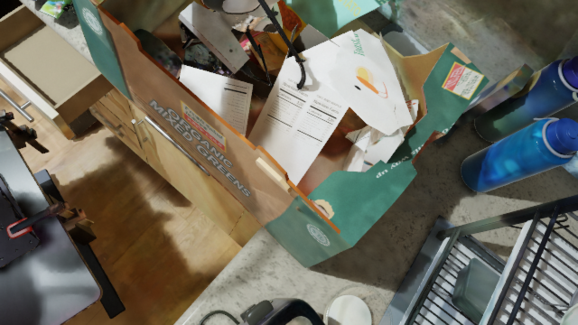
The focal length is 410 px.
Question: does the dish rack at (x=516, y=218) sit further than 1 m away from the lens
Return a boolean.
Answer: false

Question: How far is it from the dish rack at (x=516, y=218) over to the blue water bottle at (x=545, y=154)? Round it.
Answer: 0.16 m

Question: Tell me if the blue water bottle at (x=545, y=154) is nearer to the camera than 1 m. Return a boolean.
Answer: true

